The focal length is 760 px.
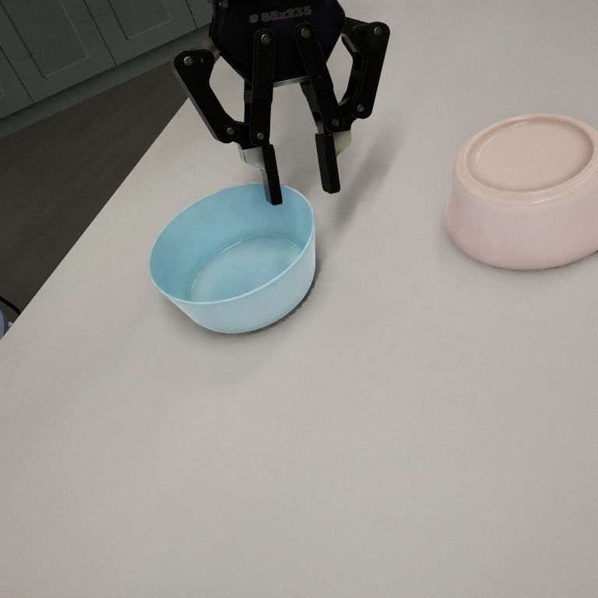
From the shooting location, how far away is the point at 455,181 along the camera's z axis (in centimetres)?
50.0

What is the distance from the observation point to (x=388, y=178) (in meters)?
0.590

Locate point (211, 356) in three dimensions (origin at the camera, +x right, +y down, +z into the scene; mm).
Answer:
(-59, 39, 512)

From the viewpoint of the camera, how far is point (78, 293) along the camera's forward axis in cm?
60.0

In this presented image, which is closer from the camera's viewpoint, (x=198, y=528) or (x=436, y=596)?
(x=436, y=596)

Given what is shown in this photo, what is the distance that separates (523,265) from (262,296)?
0.550 feet

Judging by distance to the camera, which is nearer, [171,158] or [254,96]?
[254,96]

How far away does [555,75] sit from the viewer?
0.623 m

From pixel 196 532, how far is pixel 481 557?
0.155 meters

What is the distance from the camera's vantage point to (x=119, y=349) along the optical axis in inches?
21.33

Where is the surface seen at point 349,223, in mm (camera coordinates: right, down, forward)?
(38, -57, 567)

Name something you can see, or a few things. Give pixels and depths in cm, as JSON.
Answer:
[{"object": "blue bowl", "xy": [214, 262], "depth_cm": 57.0}, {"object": "pink bowl", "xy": [494, 183], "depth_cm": 48.0}]

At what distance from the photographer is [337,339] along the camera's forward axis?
19.30 inches

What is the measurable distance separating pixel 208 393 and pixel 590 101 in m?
0.368

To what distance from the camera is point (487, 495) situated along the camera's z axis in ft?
1.275

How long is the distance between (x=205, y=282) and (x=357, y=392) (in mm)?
160

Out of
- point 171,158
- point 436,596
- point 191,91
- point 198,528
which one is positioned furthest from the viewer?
point 171,158

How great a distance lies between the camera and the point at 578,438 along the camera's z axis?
0.396m
